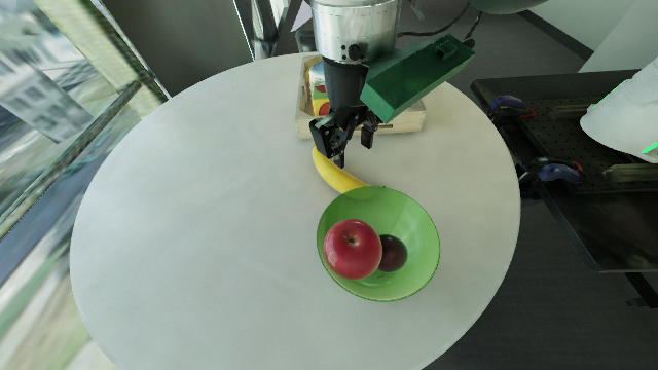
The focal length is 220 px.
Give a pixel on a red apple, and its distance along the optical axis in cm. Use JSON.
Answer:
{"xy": [359, 253], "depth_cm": 25.5}

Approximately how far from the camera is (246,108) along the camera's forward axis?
0.62m

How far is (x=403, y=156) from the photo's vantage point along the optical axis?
1.538ft

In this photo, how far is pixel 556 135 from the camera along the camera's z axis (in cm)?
54.4

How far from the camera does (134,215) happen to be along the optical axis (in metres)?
0.43

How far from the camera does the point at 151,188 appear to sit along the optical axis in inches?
18.50

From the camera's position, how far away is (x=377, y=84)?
0.19 m

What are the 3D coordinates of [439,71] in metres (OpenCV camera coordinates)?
(0.106, -0.108, 0.212)

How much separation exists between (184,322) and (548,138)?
2.731ft

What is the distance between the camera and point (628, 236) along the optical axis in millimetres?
406

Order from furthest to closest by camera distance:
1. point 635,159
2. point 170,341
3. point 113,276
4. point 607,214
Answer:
point 635,159 > point 607,214 > point 113,276 > point 170,341

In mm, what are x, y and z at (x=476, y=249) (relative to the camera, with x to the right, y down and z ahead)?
(229, 100, 345)

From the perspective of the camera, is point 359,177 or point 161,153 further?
point 161,153

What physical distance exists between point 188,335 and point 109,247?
23.8 cm

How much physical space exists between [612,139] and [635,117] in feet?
0.16

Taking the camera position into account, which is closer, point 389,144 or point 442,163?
point 442,163

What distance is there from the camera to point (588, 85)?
26.26 inches
